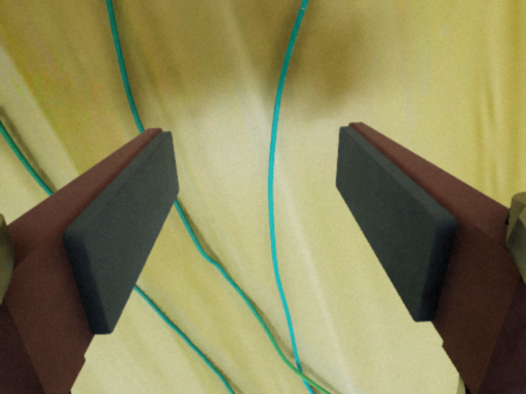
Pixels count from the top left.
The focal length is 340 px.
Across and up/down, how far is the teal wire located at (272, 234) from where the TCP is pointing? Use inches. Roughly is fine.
right by 0, down by 2
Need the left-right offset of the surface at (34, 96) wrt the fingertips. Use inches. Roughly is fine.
left by 4
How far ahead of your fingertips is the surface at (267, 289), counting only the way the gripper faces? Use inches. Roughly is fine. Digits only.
2
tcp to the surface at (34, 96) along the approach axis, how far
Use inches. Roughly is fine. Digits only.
2
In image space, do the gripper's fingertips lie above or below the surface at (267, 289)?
above
